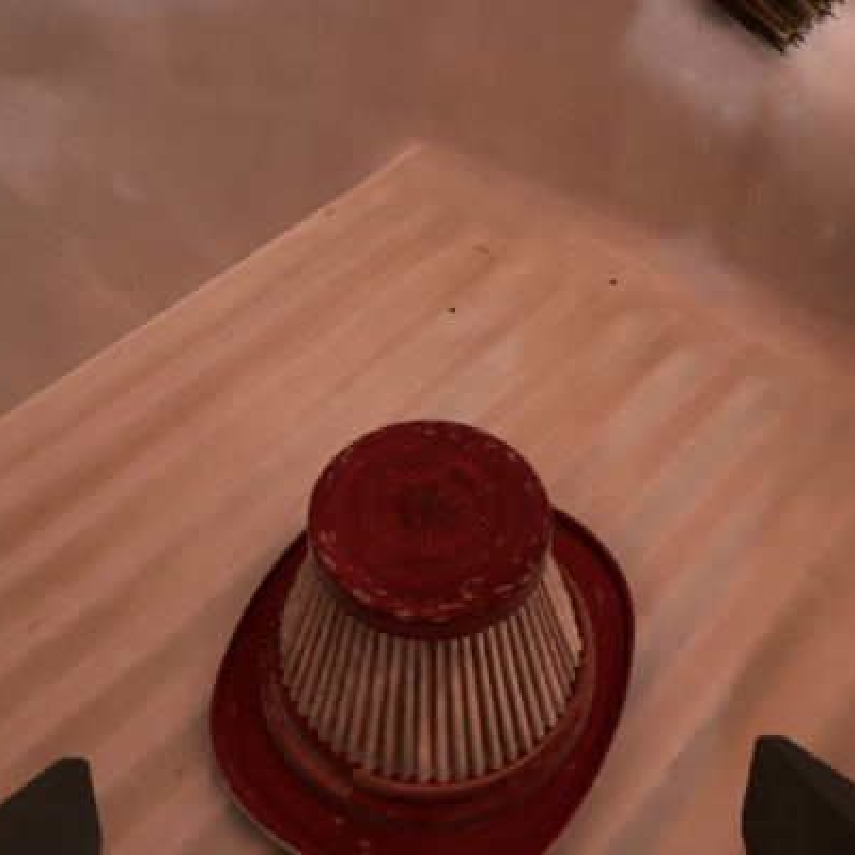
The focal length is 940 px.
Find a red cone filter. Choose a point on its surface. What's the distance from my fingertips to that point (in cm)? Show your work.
Where the fingertips would meet: pixel (418, 788), depth: about 10.8 cm
Red cone filter: pixel (415, 582), depth: about 17.0 cm
Ahead = object depth - fingertip depth = 17.0 - 10.8 = 6.2 cm
Right of the fingertips: about 0.2 cm
Down from the fingertips: about -1.3 cm
Total distance = sqrt(ahead^2 + right^2 + down^2) = sqrt(6.2^2 + 0.2^2 + (-1.3)^2) = 6.3 cm
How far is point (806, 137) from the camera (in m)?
0.297
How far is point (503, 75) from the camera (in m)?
0.356
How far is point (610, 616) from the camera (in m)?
0.232
